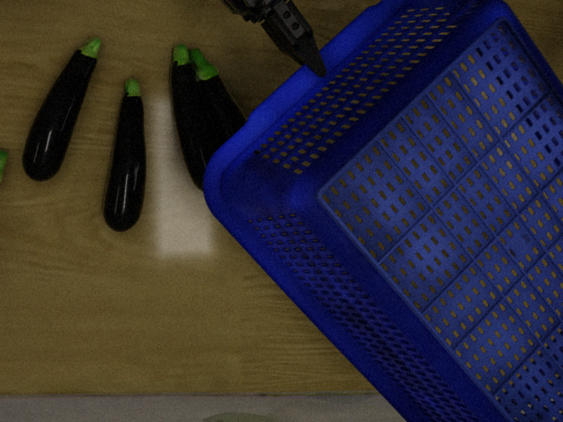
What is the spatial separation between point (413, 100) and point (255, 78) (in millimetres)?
338

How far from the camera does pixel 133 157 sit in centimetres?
61.6

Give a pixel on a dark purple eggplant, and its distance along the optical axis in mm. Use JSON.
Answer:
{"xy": [83, 62], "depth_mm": 604}

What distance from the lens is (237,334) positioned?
708 mm

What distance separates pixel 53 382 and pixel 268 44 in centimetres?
45.7

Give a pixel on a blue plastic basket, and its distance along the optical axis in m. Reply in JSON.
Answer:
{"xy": [421, 360], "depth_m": 0.402}

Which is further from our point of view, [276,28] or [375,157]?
[276,28]

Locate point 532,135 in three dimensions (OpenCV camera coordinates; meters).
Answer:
(0.169, -0.050, 0.393)

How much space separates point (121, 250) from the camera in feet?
2.174

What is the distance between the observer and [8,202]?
0.628 m

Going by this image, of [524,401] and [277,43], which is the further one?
[277,43]

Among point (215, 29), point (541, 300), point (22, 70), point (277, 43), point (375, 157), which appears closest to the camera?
point (375, 157)

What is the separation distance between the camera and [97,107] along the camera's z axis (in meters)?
0.637

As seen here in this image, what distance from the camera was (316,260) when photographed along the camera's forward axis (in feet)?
1.309

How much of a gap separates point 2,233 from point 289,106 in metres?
0.371

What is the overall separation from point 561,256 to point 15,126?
53.6cm

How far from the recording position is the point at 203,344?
70.0cm

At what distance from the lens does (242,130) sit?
44.2cm

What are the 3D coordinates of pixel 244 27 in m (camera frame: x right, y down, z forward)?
(-0.042, -0.208, 0.662)
